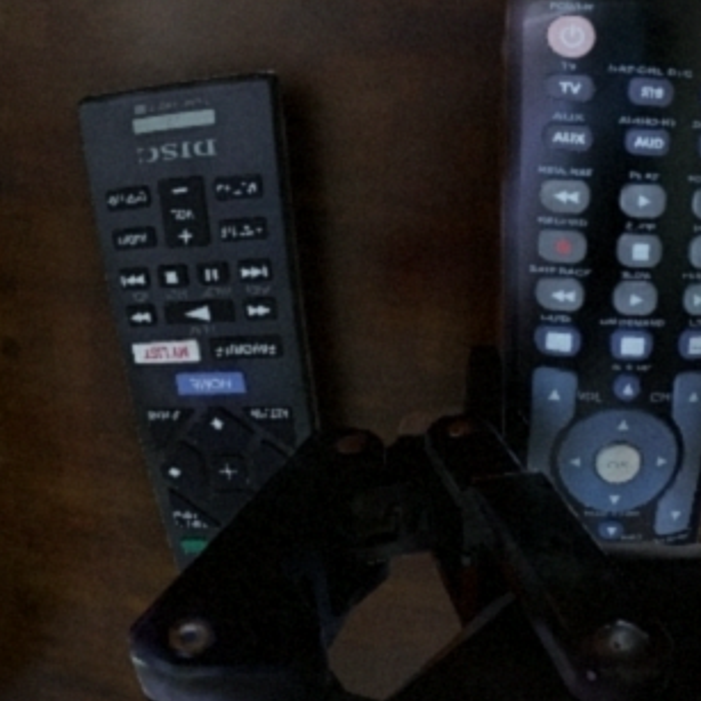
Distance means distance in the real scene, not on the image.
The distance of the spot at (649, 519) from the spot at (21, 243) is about 16.8 cm.
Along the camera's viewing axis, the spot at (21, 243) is 18.5 cm out.
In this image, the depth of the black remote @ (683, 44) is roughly 11.6 cm.
